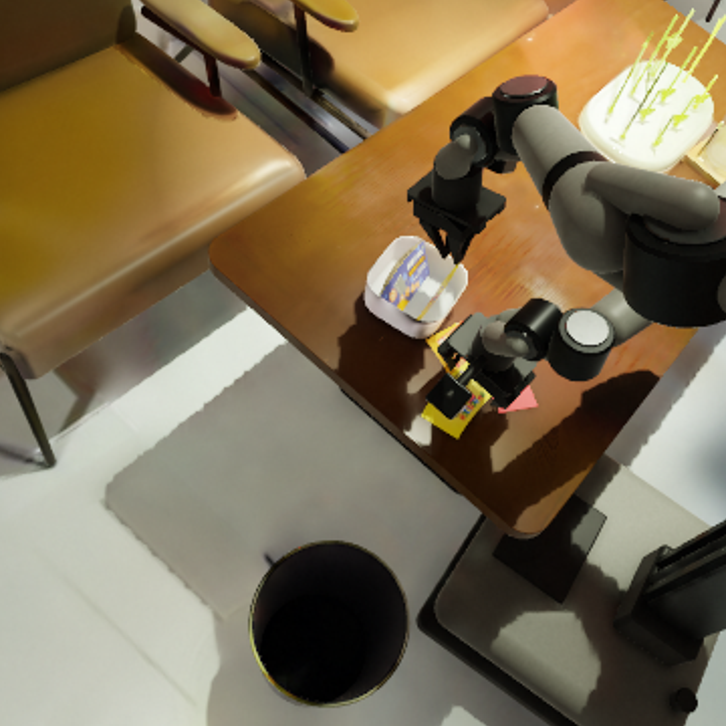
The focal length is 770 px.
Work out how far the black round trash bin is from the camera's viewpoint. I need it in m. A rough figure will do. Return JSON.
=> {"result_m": 1.4}
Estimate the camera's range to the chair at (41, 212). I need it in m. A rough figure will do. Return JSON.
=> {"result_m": 1.3}
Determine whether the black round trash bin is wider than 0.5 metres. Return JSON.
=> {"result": false}
